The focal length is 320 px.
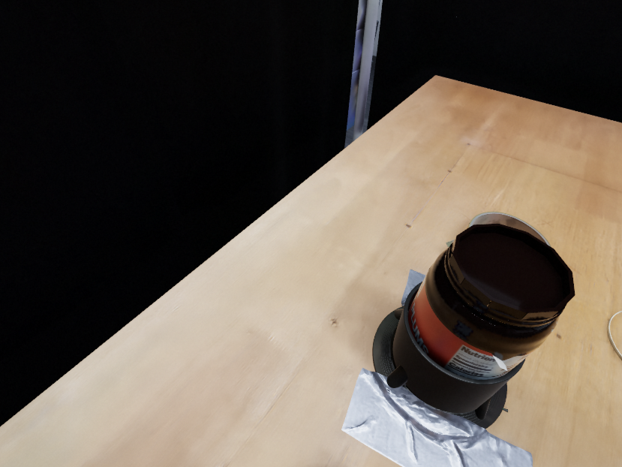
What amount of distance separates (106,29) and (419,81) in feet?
2.062

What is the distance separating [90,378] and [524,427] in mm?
334

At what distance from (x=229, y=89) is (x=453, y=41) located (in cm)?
48.3

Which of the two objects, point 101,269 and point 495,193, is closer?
point 495,193

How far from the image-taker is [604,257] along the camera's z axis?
348 mm

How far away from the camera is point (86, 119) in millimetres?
387

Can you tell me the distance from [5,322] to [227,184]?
0.431m

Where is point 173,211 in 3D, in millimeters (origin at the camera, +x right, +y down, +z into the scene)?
(-236, -39, 540)

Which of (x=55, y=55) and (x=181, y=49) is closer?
(x=55, y=55)

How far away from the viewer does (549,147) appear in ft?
1.622

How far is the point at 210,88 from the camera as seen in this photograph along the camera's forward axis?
55.6 cm

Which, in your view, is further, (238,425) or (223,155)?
(223,155)

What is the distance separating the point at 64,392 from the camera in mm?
248

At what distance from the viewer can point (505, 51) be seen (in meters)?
0.629

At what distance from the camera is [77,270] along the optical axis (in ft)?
1.589

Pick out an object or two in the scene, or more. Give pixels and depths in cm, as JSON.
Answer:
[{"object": "black jar holder", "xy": [421, 374], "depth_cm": 22.0}]

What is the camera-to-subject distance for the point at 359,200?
40.5cm

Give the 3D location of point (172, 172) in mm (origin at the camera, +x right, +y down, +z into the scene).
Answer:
(-264, -118, 598)
